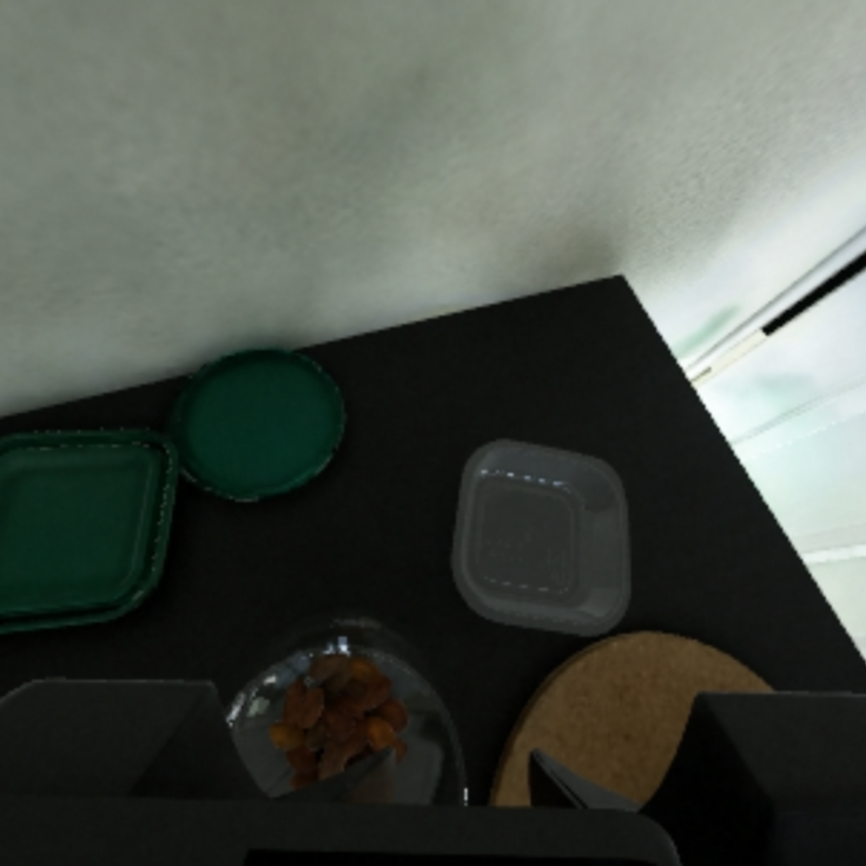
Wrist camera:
<question>Which way and how far, on each of its three axes, should the hand travel to reach the clear plastic container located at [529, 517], in cm?</question>
<answer>Right 3.6cm, up 0.5cm, forward 14.0cm.</answer>
<question>Need to know: does aligning with the green round plastic lid located at [296, 411] require a leftward move of the jaws? Reply YES or NO.</question>
<answer>YES.</answer>
<question>Given the gripper's current pointing direction, how far ahead of the fingertips is the spot at [769, 520], in cm?</question>
<answer>17.2cm.</answer>
<question>Move the end effector until it points at the green square tub lid located at [93, 563] — how far in each direction, sideways and vertical, in cm?</question>
<answer>Left 17.3cm, up 0.8cm.</answer>
<question>Looking at the image, is the spot at [649, 589] situated on the gripper's left or right?</question>
<answer>Right.</answer>
<question>Would the gripper still be short of the green square tub lid located at [93, 563] after advancing 20cm in the direction it points? Reply YES or NO.</question>
<answer>NO.</answer>
<question>Say the depth of the green round plastic lid located at [296, 411]. Measure in cm.</question>
<answer>26.7cm.</answer>
<question>The spot at [649, 589]: how far in front of the fingers, along the direction the hand points, in cm?</question>
<answer>13.0cm.</answer>
